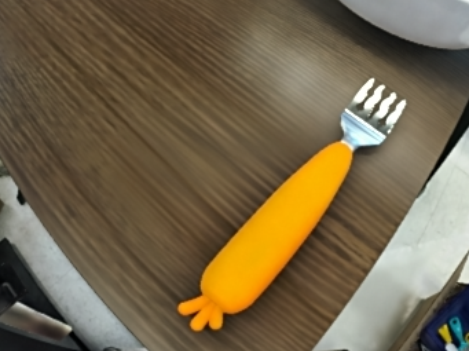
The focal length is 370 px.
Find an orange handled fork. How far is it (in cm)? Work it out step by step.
Position in the image: (288, 218)
Edge pixels: (274, 192), (314, 227)
Span in pixels = √((314 − 274)² + (227 − 192)²) = 53 px
Physical span ≈ 2.0 cm
Depth = focal length × physical span / span in pixels = 370 × 2.0 / 53 = 14.0 cm
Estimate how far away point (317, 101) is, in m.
0.20
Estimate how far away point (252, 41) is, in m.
0.22
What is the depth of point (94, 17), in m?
0.22
